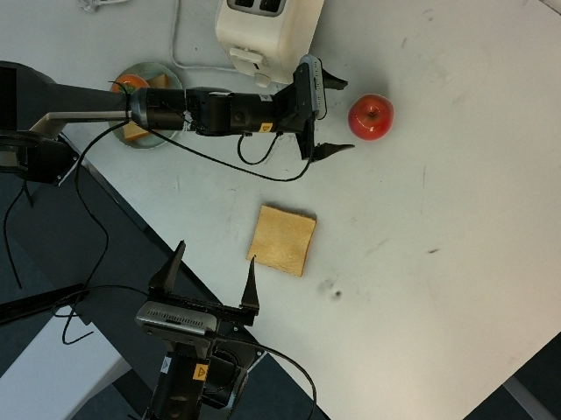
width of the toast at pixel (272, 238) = 4.3 inches
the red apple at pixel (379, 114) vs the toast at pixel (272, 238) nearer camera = The red apple
